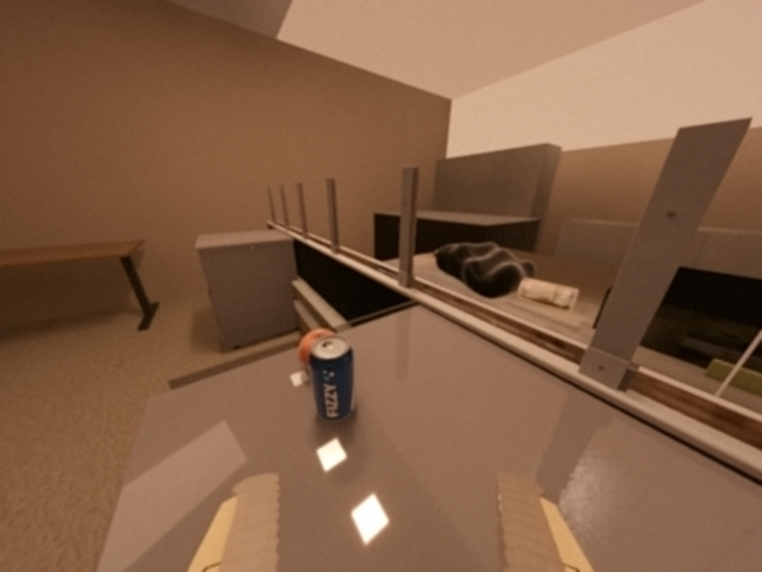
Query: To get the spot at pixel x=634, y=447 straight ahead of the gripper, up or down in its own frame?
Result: down
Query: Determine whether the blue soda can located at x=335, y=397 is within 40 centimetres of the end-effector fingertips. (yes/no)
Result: yes
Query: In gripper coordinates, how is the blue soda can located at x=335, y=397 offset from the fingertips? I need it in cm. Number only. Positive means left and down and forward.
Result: (6.7, 4.2, 19.4)
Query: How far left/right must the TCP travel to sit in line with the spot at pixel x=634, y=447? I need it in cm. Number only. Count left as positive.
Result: -34.7
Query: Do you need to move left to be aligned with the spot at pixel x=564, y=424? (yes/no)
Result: no
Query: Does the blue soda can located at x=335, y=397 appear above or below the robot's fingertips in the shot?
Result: above
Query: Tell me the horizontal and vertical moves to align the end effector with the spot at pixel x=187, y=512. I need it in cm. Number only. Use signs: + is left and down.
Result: (21.4, 13.4)
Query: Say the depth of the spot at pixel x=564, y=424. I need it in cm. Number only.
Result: 34.5
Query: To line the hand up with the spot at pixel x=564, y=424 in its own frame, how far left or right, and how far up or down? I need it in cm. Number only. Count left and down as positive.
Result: (-27.4, 9.4)
